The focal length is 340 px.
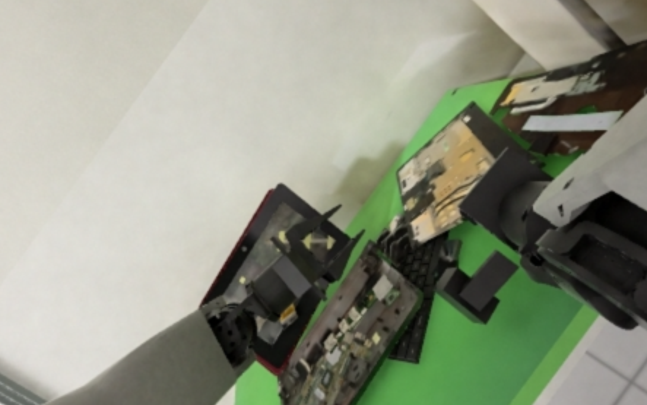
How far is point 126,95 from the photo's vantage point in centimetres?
62.1

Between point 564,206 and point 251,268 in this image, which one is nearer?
point 564,206

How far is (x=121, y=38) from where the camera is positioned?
598 millimetres

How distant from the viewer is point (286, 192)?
558 millimetres

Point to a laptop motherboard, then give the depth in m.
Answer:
(329,372), 0.489 m

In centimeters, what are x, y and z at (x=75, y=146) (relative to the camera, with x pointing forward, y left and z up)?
(62.2, 47.8, 10.9)

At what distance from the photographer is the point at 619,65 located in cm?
37.8

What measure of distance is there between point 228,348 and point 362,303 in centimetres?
19.5

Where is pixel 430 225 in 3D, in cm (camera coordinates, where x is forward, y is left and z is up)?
(47.7, -14.3, -2.8)

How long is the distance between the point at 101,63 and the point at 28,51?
0.124 m

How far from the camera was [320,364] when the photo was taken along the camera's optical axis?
52.2cm

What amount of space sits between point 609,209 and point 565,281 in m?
0.040

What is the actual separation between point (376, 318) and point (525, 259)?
279 mm

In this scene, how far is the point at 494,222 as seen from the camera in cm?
30.0

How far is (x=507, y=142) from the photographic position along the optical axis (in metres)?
0.450

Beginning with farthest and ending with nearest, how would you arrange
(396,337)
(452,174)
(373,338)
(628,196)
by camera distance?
(452,174) > (373,338) > (396,337) > (628,196)

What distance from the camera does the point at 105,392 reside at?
0.301m

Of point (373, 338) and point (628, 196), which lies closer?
point (628, 196)
